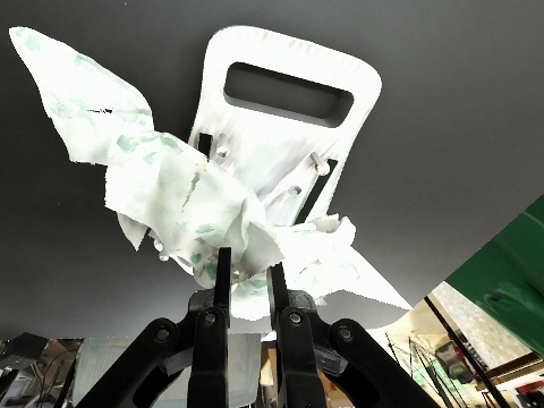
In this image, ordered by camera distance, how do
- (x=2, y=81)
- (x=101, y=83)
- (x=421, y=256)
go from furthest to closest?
(x=421, y=256)
(x=2, y=81)
(x=101, y=83)

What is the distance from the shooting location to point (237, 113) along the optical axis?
0.169 meters

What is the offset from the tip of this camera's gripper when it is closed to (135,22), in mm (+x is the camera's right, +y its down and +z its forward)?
(-75, -153, 2)

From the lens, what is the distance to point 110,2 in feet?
0.429

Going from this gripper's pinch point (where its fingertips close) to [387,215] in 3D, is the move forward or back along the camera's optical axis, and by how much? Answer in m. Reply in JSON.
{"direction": "forward", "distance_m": 0.168}

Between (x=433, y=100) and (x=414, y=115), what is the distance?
0.016 metres

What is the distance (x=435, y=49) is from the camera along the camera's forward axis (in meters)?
0.192

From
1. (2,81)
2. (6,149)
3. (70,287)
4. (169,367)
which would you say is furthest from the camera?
(70,287)

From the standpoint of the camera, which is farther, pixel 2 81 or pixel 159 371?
pixel 2 81

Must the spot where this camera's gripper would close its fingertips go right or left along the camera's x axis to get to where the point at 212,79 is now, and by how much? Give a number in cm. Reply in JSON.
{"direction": "left", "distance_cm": 2.6}

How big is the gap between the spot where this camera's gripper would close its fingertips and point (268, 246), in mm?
22

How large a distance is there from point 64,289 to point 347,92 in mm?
432

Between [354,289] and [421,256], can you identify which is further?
[421,256]

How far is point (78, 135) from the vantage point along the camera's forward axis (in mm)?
132

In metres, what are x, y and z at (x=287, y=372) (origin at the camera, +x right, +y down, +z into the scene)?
(0.004, 0.056, 0.078)

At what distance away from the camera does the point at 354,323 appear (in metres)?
0.098

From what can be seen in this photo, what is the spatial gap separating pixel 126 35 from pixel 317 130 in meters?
0.152

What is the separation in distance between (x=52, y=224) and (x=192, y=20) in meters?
0.252

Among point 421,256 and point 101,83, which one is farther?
point 421,256

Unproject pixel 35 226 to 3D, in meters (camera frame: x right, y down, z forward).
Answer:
(-0.264, 0.025, 0.220)

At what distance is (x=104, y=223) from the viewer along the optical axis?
23.5 centimetres

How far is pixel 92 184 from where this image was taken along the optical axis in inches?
7.98

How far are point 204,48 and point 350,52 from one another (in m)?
0.107

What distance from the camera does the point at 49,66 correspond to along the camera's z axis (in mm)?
109

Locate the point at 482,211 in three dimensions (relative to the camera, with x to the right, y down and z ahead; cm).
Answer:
(25.7, 0.9, 32.9)

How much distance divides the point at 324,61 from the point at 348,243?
12.1 cm

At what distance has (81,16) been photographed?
131 millimetres
